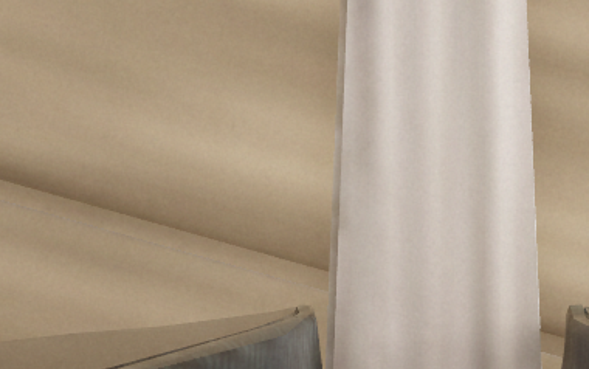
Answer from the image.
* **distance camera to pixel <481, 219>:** 8 centimetres
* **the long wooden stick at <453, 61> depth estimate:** 8 centimetres
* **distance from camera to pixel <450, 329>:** 8 centimetres
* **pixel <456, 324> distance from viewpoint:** 8 centimetres
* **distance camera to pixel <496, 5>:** 8 centimetres
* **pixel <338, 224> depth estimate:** 8 centimetres
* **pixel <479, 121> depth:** 8 centimetres
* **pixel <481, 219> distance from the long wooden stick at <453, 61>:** 1 centimetre
